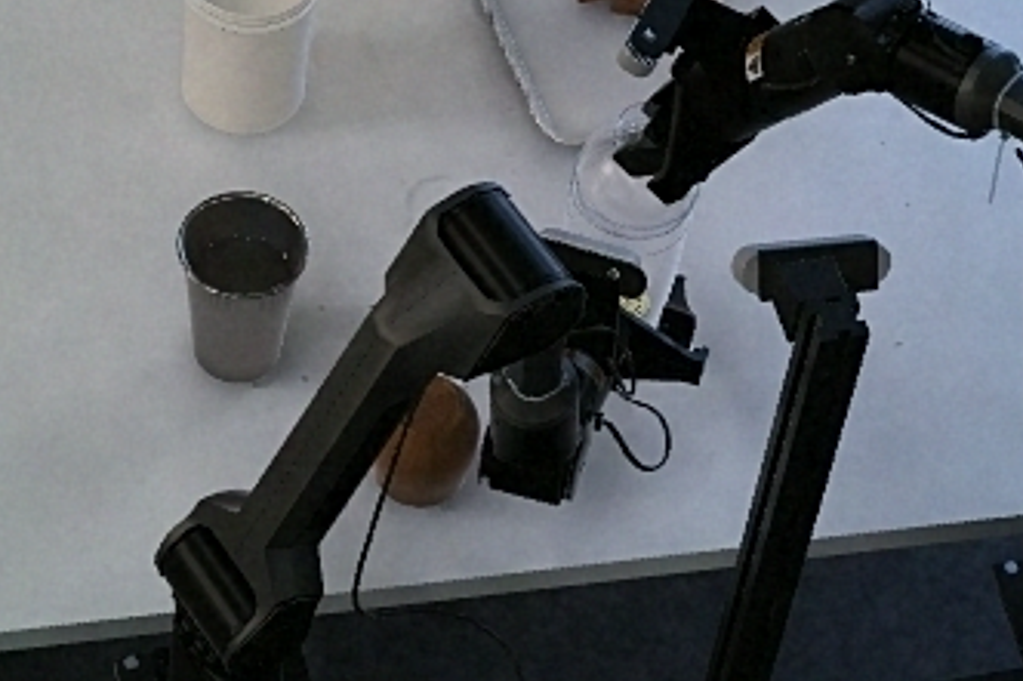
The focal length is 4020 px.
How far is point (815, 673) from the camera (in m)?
3.549
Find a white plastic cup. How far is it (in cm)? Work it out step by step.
Location: (257, 87)
Opposite edges: (184, 23), (311, 23)
Apparent size = 311 - 184 = 127 px
Actual size ≈ 9.0 cm
Distance from the camera = focal length × actual size / apparent size = 4020 × 9.0 / 127 = 284.9 cm
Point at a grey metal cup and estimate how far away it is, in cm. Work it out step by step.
Location: (248, 275)
Opposite edges: (188, 294), (298, 277)
Apparent size = √((298 - 188)² + (294 - 277)²) = 111 px
Actual size ≈ 7.9 cm
Distance from the camera = focal length × actual size / apparent size = 4020 × 7.9 / 111 = 286.1 cm
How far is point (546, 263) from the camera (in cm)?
238.0
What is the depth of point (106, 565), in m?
2.709
